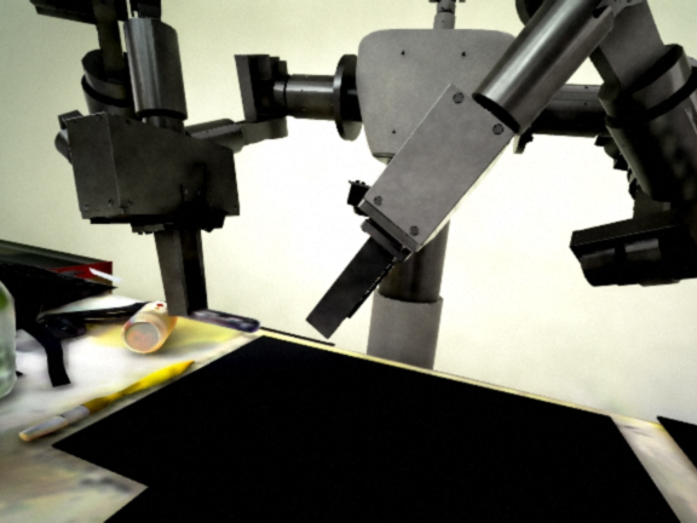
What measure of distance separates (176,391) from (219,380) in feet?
0.18

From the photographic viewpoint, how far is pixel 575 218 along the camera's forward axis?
60.85 inches

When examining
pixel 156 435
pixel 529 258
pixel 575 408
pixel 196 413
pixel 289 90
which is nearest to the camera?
pixel 156 435

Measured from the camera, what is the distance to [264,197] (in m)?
2.13

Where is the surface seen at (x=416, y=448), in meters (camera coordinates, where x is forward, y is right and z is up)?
(0.416, 0.080, -0.217)

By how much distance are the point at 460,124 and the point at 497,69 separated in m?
0.09

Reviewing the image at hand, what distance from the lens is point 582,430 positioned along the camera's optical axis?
1.560 ft

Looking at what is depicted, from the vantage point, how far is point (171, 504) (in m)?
0.32

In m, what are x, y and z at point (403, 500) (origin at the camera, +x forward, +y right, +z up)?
(0.340, 0.053, -0.226)

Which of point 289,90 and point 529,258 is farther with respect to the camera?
point 529,258

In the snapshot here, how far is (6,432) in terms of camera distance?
0.41 metres

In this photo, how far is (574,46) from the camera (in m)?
0.22

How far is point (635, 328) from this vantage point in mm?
1500

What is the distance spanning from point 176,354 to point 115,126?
40.6cm

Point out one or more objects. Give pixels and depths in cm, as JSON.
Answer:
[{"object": "yellow brush", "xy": [76, 415], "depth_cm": 42.6}, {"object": "glue bottle", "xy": [150, 328], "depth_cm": 59.7}]

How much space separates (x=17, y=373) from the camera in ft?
1.70

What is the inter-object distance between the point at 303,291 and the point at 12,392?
5.353ft
